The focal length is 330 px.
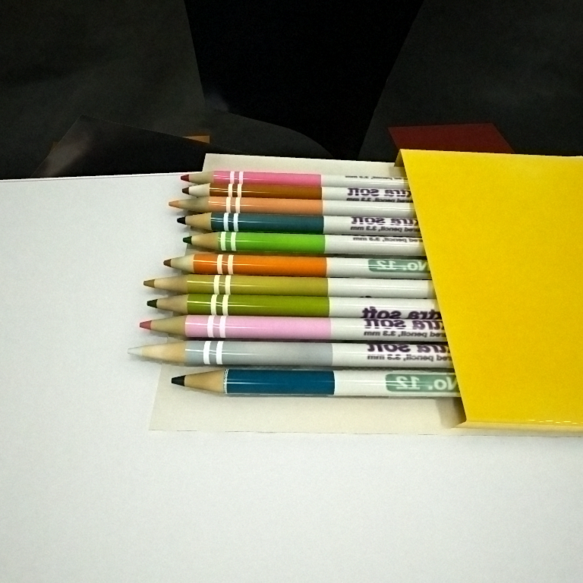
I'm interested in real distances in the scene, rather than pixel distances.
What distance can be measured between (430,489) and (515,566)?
0.96 inches

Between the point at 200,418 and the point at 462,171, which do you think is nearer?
the point at 200,418

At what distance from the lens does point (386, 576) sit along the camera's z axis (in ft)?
0.27

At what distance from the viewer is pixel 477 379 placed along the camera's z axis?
3.80 inches

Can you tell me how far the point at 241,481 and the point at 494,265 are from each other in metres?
0.11

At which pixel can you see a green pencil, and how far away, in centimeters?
[352, 243], 12.6 centimeters

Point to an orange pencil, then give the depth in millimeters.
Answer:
[245,262], 119 millimeters

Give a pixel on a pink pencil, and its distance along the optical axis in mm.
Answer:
[264, 326], 106 mm

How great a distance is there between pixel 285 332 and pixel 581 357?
91 millimetres

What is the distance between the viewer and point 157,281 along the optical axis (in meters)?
0.12

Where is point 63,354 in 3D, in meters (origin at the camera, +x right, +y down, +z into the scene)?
(-0.073, 0.020, 0.107)

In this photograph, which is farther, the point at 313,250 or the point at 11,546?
the point at 313,250

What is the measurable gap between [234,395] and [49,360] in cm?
6.0

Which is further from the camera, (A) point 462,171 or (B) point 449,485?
(A) point 462,171

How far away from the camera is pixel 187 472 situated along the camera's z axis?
9.1 cm

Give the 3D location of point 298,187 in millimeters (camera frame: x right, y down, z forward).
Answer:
(3, -44, 140)

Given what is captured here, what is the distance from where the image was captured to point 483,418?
91 mm

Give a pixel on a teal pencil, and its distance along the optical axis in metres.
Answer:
(363,225), 0.131 metres

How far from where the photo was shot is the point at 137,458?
0.302 ft

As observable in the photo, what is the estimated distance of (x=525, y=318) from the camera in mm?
109

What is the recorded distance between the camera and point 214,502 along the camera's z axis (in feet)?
0.29

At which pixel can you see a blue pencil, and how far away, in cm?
[276,377], 9.7 cm

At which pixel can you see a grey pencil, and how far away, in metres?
(281, 351), 0.101 metres
